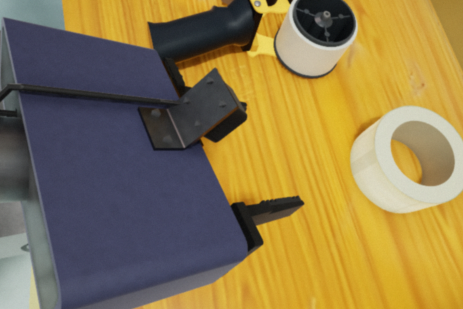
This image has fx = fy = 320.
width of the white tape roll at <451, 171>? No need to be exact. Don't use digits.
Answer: twelve centimetres
